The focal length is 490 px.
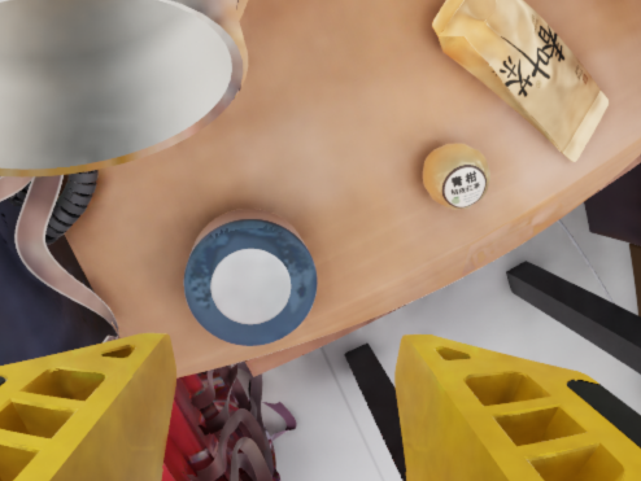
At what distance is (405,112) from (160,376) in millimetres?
212

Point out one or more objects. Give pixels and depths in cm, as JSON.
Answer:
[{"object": "beige tea packet", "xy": [514, 66], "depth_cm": 24.1}, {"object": "coiled phone cord", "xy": [64, 208], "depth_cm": 22.5}, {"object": "dark blue thermos flask", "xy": [91, 57], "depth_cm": 9.3}, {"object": "small wrapped ball", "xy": [463, 167], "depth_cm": 23.6}]

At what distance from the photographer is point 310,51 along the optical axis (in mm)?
243

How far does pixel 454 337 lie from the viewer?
797mm

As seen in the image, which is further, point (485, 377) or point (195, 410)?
point (195, 410)

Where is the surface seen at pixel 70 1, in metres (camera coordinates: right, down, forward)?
(-0.058, -0.056, 0.094)

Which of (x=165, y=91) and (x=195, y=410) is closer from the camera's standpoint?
(x=165, y=91)

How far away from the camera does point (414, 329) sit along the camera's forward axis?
78.0cm

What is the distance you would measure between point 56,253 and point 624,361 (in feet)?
1.999

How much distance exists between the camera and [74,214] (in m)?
0.237

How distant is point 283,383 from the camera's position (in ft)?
2.506

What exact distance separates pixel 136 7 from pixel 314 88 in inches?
6.30

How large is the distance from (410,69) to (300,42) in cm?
6.3

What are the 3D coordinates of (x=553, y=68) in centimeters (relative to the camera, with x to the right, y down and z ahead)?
(13.6, -9.4, 24.5)

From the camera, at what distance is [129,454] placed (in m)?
0.069

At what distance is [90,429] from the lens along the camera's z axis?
5.5 centimetres

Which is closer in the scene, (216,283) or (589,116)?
(216,283)

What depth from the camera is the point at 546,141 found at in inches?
10.92
